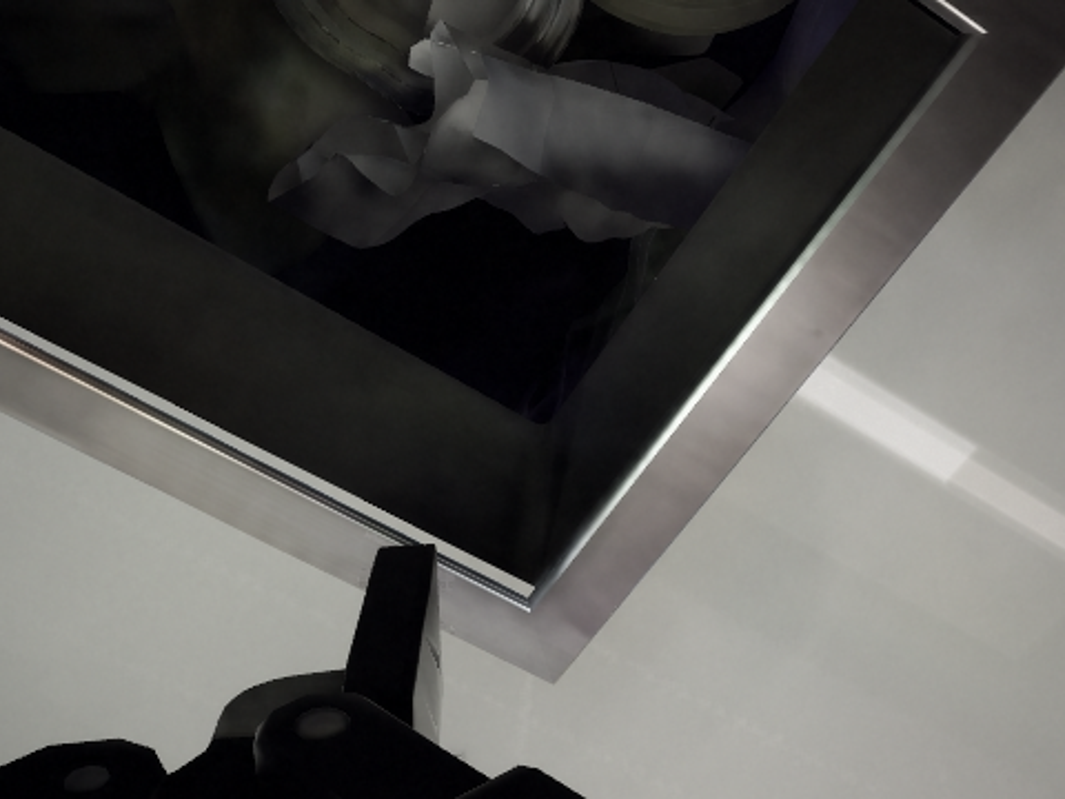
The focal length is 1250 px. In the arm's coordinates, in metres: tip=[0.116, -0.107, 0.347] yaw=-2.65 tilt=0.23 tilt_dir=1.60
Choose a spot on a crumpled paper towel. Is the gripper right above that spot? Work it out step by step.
Crumpled paper towel: pixel (597, 120)
Going straight down, the gripper lands at: (682, 27)
Error right in the image ≈ -0.029 m
Error up in the image ≈ -0.018 m
Image right, in the arm's axes = (cos(yaw), sin(yaw)) = (cos(-2.65), sin(-2.65)) = (-0.882, -0.472)
Image up, in the arm's axes = (-sin(yaw), cos(yaw)) = (0.472, -0.882)
Move = error right × image right + error up × image up = -0.029 × (-0.882, -0.472) + (-0.018) × (0.472, -0.882) = (0.017, 0.030) m
Goal = tip + move = (0.116, -0.107) + (0.017, 0.030) = (0.133, -0.077) m
Distance to move = √(0.017² + 0.030²) = 0.034 m
Lined up (within 0.02 m)? 0.034 ≥ 0.02, so no
